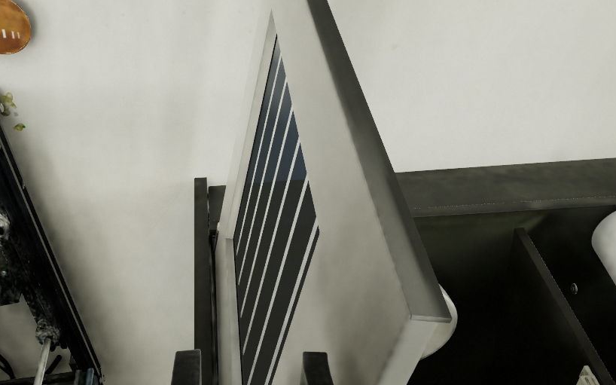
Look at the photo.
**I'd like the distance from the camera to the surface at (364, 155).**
21.2 cm

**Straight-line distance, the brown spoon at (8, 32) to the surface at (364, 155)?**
41.3 cm

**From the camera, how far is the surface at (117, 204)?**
64.3 cm

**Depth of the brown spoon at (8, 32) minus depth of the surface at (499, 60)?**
-9.0 cm

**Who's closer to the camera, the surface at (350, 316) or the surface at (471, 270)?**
the surface at (350, 316)

